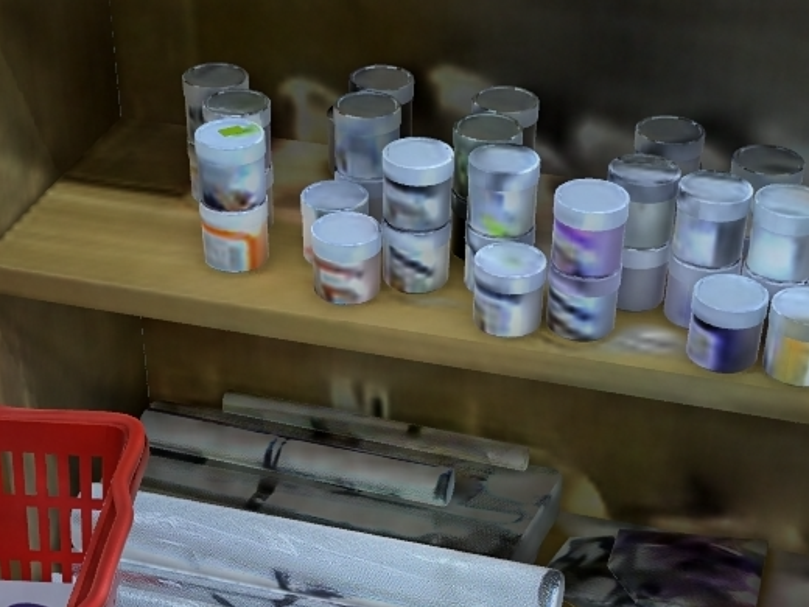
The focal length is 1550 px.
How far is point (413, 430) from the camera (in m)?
1.514
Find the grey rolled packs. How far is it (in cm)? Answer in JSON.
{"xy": [409, 477], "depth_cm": 143.8}
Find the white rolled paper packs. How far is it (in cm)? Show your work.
Location: (442, 598)
Edges: (337, 602), (351, 531)
Span in pixels = sqrt((351 - 337)^2 + (602 - 531)^2) = 72 px
Real span: about 6.5 cm
Distance = focal length * real span / span in pixels = 1550 * 6.5 / 72 = 139.9 cm
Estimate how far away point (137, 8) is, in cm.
136.9
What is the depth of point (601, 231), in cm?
107.9
